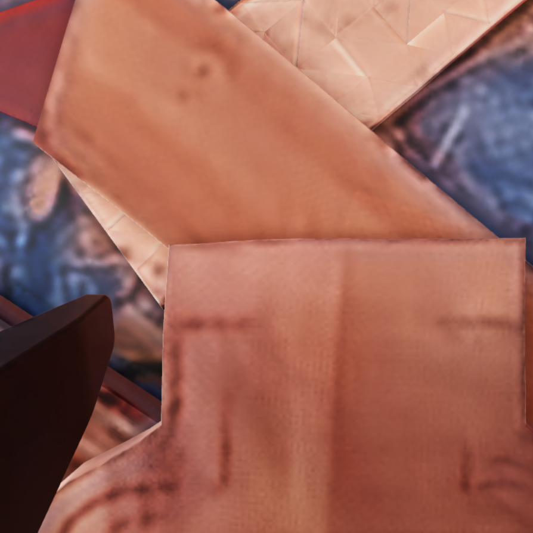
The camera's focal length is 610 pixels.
required lateral move for the spot at pixel (217, 448)	left
in-plane offset from the gripper axis to the spot at pixel (427, 204)	right 0.8 in, up 0.5 in
forward gripper travel left to the spot at pixel (427, 204)	1.4 in
Hand cam up/down from the gripper axis for the spot at pixel (217, 448)	down
